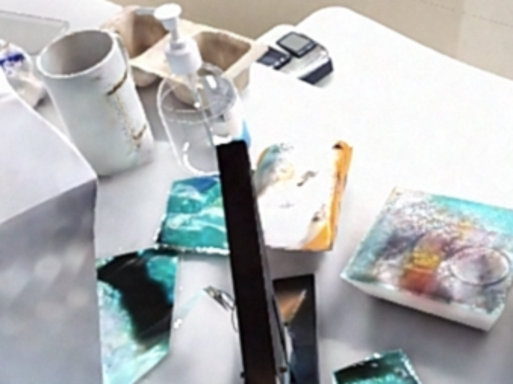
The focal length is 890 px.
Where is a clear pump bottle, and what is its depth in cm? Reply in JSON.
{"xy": [217, 112], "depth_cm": 81.6}
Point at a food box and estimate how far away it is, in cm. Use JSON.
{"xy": [454, 268], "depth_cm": 68.6}
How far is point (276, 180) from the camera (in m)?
0.780
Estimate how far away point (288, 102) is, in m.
0.929
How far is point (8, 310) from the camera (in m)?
0.615
